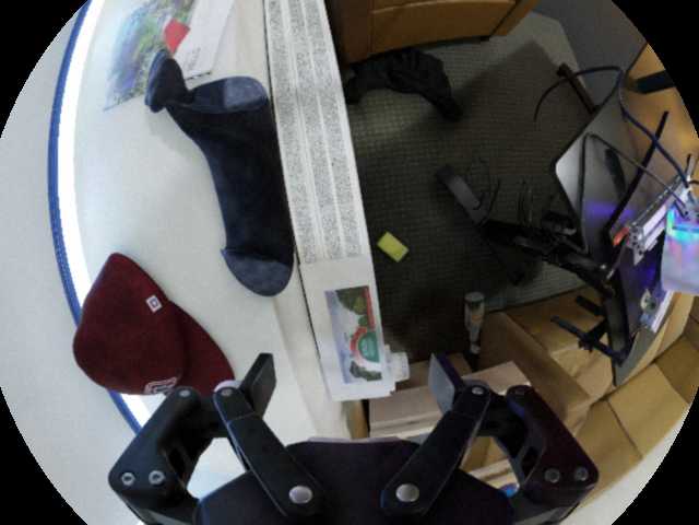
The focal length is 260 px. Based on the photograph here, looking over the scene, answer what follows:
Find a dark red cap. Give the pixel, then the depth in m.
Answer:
[147, 362], 0.215 m

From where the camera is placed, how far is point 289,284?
15.17 inches

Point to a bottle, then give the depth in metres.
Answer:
(474, 310), 0.985 metres

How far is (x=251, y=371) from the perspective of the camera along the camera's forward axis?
0.350 ft

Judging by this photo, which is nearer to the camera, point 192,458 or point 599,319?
point 192,458

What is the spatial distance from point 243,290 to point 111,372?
0.204 metres

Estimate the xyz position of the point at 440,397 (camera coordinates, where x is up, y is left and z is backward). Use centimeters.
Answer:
(-6.6, -4.5, -10.8)

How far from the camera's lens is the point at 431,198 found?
3.190 feet

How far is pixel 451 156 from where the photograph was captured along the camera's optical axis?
3.043 feet

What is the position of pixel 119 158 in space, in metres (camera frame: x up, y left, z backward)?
(0.143, 0.316, -0.228)

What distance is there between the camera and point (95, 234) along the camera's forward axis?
256mm

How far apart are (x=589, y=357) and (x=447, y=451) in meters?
1.083

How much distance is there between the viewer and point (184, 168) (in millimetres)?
231

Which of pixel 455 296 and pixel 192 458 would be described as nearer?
pixel 192 458

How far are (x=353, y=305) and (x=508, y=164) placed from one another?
978mm

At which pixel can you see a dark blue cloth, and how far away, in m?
[268, 264], 0.225 m

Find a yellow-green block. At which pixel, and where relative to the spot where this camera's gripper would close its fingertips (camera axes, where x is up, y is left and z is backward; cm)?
[395, 247], offset (11.5, -18.3, -85.8)

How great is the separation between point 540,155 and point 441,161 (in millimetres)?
525

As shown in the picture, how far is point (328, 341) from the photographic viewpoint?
45.5 cm

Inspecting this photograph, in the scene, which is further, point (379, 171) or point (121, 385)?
point (379, 171)

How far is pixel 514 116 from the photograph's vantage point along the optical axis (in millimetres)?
856
